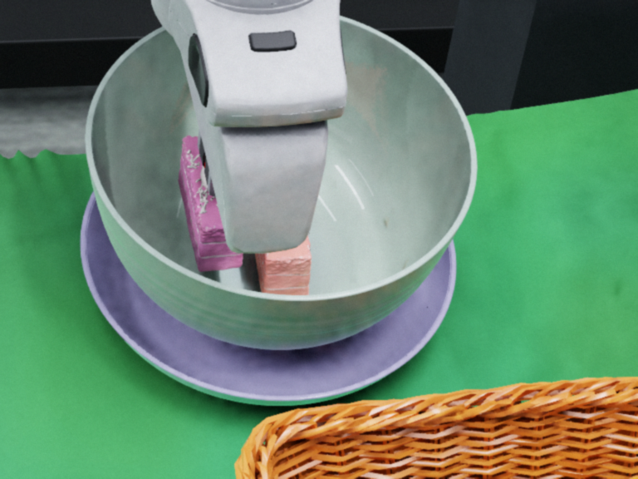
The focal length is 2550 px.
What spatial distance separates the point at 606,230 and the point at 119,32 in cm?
96.0

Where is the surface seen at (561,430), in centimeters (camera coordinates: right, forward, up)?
(11.8, 123.7, -9.3)

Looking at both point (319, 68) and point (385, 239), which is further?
point (385, 239)

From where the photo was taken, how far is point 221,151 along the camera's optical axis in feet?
3.82

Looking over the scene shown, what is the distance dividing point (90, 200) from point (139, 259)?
0.11 meters

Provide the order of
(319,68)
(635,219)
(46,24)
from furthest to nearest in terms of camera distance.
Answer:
(46,24) > (635,219) > (319,68)

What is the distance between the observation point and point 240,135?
1160mm

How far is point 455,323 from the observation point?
1362 mm

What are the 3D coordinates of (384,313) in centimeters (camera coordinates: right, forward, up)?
(3.3, 128.0, -3.7)

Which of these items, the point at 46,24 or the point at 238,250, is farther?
the point at 46,24

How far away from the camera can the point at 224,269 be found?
1.31 metres

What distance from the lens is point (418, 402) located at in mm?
1213

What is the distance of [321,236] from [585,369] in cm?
15.8

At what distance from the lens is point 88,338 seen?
1.33 meters

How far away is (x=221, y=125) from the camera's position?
1.15 metres

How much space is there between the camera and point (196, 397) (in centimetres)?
131.2

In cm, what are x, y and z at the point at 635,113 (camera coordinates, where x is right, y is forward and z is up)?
(18.4, 147.8, 7.3)

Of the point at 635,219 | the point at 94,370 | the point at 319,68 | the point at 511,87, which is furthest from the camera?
the point at 511,87

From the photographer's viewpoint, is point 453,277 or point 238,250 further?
point 453,277

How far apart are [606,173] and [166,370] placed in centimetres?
30.8

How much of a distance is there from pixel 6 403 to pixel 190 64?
230mm

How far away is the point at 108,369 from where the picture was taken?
131.7 centimetres

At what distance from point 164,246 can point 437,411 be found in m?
0.21
